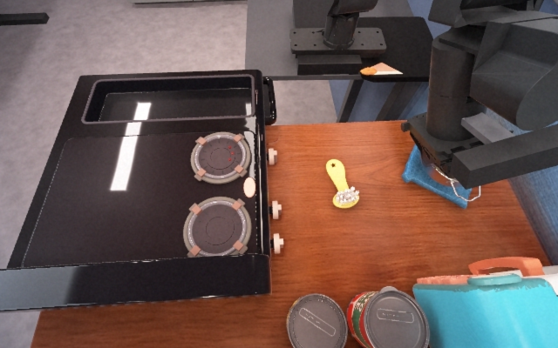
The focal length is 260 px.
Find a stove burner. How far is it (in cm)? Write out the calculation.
Pixel: (219, 217)
Edge pixels: (184, 228), (251, 224)
Apparent size = sqrt((251 - 184)^2 + (228 - 224)^2) = 67 px
True size ≈ 8.7 cm
Depth = focal length * true size / apparent size = 260 * 8.7 / 67 = 33.8 cm
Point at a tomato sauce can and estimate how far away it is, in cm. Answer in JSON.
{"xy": [361, 327], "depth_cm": 28.5}
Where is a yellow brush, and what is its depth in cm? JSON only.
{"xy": [343, 201], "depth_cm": 39.0}
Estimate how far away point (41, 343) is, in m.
0.328
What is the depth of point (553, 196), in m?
0.373
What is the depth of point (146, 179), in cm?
37.1
